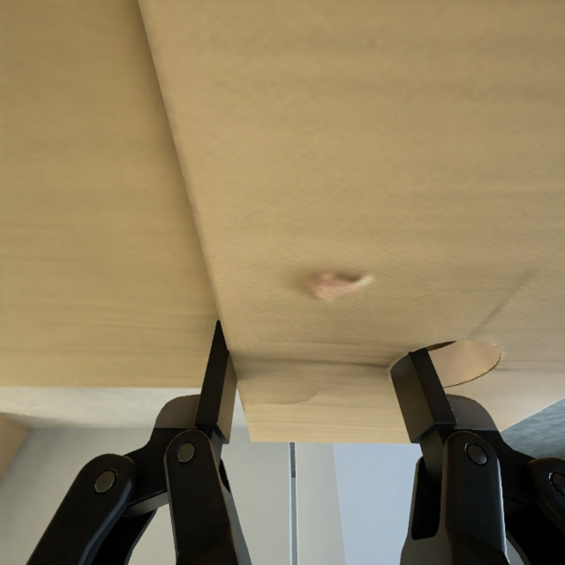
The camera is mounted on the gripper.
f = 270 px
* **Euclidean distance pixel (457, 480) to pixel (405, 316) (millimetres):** 41
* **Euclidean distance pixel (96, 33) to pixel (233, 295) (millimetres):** 57
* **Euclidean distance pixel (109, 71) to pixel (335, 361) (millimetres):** 98
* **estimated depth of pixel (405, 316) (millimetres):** 78
